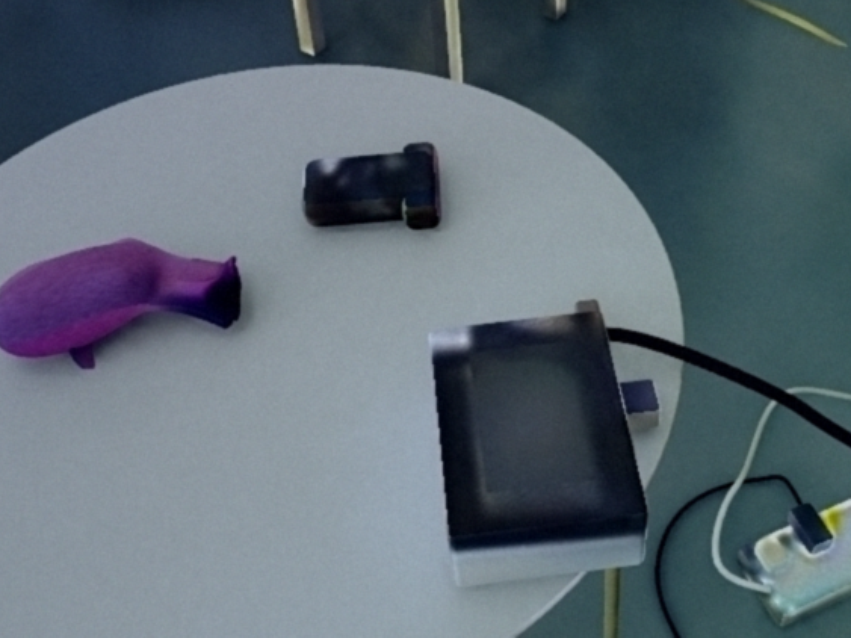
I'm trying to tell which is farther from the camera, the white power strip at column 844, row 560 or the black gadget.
white power strip
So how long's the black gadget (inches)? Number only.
3.5
